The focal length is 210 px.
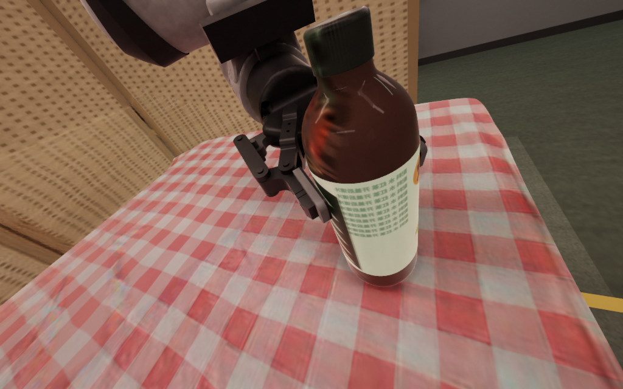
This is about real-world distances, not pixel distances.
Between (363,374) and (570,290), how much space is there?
0.526ft

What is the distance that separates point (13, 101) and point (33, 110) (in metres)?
0.033

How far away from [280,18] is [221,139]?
0.528 m

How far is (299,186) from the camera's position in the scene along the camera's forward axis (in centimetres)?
13.9

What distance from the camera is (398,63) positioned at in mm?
681

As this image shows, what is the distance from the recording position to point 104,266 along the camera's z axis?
34.0 centimetres

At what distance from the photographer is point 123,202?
743 millimetres

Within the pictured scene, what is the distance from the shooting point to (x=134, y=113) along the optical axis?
2.622 feet

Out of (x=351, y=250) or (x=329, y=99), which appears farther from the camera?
(x=351, y=250)

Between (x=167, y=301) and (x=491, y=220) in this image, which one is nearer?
(x=491, y=220)

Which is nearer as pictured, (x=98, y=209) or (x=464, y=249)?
(x=464, y=249)

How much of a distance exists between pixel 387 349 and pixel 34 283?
23.00 inches

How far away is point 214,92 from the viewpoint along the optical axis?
2.349 feet

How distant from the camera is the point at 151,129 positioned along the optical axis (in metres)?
0.852

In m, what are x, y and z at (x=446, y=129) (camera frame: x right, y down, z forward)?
(0.214, -0.103, 0.329)

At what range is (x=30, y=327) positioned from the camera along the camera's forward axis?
289 mm

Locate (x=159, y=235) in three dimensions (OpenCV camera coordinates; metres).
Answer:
(-0.262, 0.071, 0.358)
